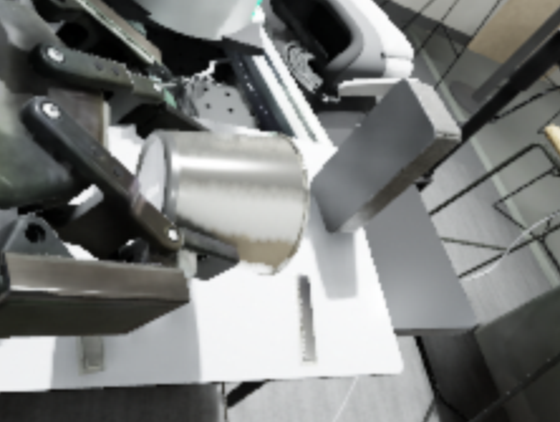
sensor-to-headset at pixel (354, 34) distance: 532mm
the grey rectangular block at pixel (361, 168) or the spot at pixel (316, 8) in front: the grey rectangular block at pixel (361, 168)
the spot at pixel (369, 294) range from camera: 349mm
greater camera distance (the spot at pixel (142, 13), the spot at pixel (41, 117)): the spot at pixel (142, 13)
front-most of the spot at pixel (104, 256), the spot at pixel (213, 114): the spot at pixel (104, 256)
